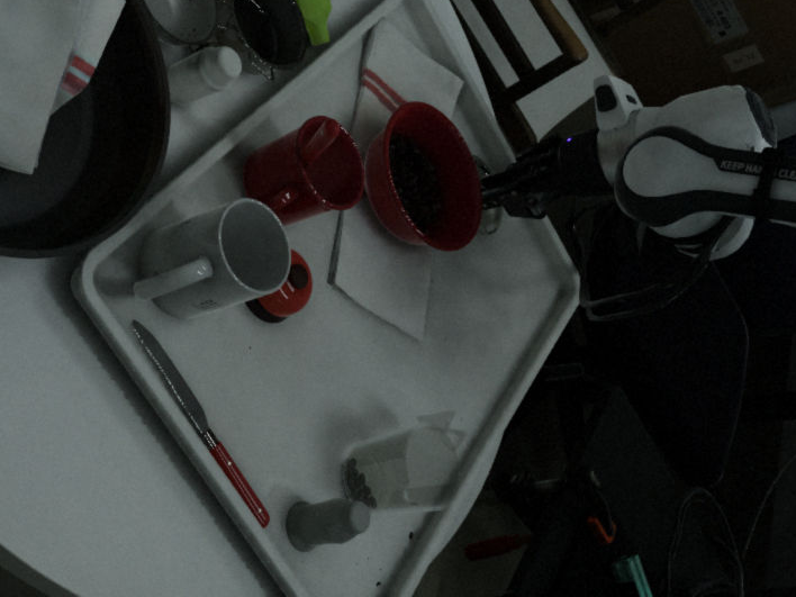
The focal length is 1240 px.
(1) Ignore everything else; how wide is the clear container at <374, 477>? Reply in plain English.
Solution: roughly 7.6 centimeters
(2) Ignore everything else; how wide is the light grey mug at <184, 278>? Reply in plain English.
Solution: roughly 8.0 centimeters
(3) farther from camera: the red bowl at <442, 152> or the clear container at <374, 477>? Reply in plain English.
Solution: That would be the red bowl.
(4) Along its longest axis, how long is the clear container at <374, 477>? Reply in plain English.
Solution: Roughly 10.8 centimeters.
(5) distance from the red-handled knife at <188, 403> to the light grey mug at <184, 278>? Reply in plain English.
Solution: About 12.4 centimeters apart.
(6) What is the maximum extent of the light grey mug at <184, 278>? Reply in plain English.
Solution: I'd guess 13.4 centimeters.
